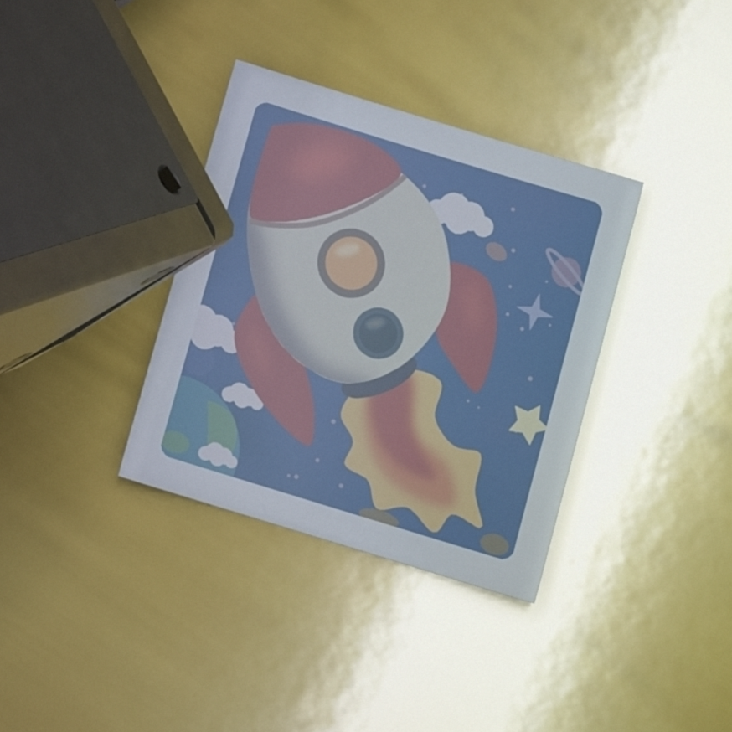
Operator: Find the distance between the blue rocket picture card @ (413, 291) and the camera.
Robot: 533 mm
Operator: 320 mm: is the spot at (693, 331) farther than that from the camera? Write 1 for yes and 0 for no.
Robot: 1
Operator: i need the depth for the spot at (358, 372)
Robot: 532 mm
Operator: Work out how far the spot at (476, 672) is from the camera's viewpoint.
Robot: 529 mm
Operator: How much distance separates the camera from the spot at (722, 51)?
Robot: 537 mm
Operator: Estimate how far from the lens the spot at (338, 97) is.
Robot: 535 mm
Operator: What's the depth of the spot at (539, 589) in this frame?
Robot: 530 mm
